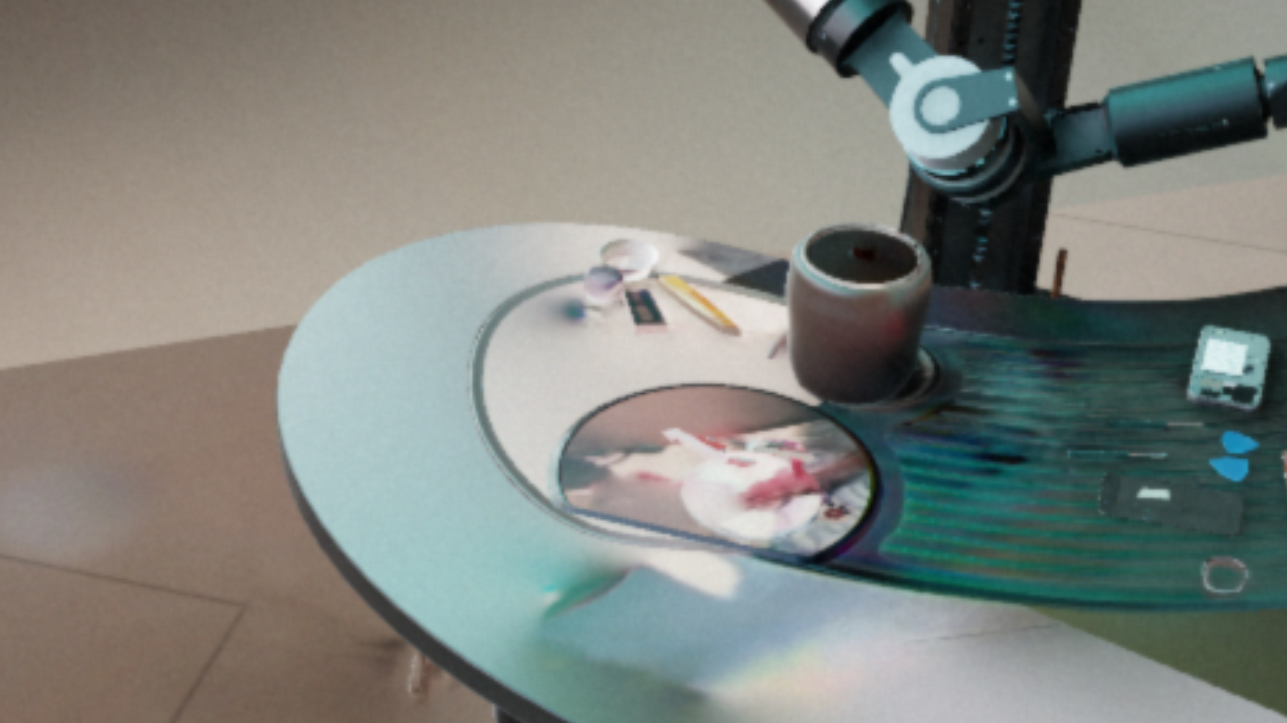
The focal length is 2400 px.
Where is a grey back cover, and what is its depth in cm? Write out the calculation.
Position in the image: (1179, 504)
Opposite edges: (1100, 491), (1242, 515)
Size in the image = sqrt((1242 - 1100)**2 + (515 - 491)**2) = 144 px
True size ~ 11.1 cm
Depth = focal length * true size / size in the image = 2400 * 11.1 / 144 = 185.0 cm
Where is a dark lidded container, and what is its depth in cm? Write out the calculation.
Position in the image: (826, 326)
Opposite edges: (787, 314), (927, 314)
Size in the image = 927 - 787 = 140 px
True size ~ 11.3 cm
Depth = focal length * true size / size in the image = 2400 * 11.3 / 140 = 193.7 cm
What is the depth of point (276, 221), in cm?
345.3
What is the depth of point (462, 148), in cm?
363.8
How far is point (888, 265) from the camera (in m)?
1.927
